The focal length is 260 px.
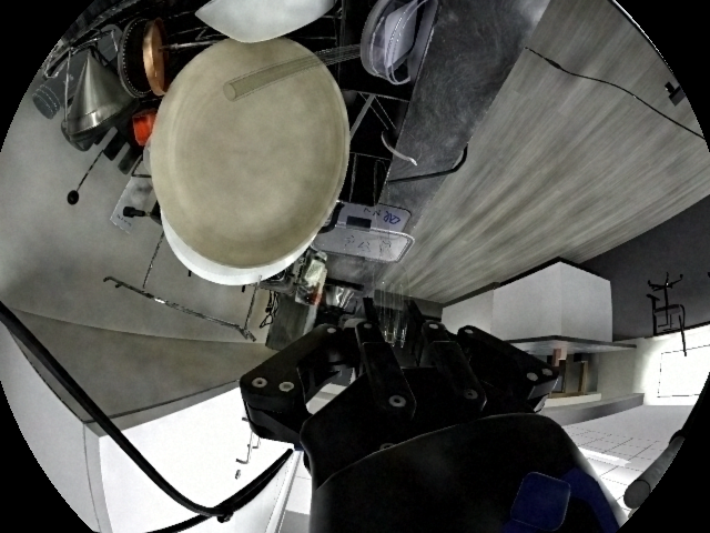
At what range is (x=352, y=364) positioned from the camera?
0.403 feet

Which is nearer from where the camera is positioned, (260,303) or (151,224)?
(151,224)

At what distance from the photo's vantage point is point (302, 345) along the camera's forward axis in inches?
4.11

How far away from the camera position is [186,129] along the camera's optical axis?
0.210m

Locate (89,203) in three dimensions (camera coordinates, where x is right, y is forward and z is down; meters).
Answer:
(-0.454, 0.260, -0.107)

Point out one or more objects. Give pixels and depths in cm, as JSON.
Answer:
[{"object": "metal cone", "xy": [114, 109], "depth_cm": 13.7}, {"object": "copper lid", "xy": [151, 71], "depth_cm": 11.9}, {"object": "clear tube", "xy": [296, 67], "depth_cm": 9.4}]

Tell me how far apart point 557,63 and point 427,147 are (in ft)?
3.365

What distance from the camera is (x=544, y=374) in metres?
0.081

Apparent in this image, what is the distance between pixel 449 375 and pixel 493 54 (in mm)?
347

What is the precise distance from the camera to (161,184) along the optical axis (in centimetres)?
22.0

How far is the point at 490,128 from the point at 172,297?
5.261 feet

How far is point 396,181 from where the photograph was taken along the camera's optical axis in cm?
39.8

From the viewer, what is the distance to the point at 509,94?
894 millimetres

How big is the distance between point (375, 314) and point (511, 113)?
4.674ft

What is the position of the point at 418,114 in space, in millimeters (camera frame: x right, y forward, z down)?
(97, 335, -230)

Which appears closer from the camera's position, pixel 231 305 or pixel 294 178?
pixel 294 178

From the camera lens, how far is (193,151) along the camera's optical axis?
0.221 meters

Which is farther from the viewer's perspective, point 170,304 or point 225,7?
point 170,304
